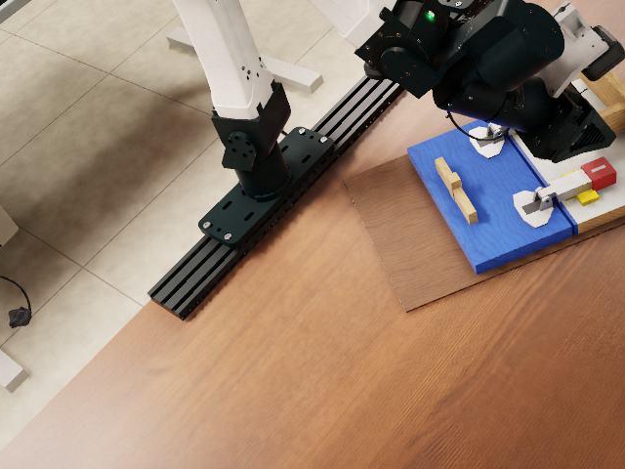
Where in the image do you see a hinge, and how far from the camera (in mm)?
[534, 209], 903 mm

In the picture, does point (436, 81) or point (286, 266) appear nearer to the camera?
point (436, 81)

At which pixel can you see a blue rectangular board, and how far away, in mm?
(450, 172), 951 mm

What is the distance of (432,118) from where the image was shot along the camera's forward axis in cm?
107.6

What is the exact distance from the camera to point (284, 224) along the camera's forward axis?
1022 millimetres

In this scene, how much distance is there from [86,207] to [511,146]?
160.5 cm

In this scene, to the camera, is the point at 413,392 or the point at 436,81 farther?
the point at 413,392

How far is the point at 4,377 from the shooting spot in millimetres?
1941

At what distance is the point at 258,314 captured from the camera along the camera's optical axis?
940mm

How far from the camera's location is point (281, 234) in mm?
1012

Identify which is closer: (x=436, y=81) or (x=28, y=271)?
(x=436, y=81)

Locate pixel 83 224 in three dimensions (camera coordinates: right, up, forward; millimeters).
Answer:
(-638, 29, 2276)

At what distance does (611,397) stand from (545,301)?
126 millimetres

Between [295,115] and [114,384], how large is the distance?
1.514m

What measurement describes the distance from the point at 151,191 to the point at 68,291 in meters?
0.368

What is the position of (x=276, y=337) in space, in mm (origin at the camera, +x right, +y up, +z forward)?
(-40, -115, 912)

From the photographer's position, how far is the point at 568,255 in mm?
881

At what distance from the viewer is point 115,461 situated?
0.862 metres

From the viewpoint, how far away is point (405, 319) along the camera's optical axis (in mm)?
883

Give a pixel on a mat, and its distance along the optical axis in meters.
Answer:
(404, 253), 0.937 meters
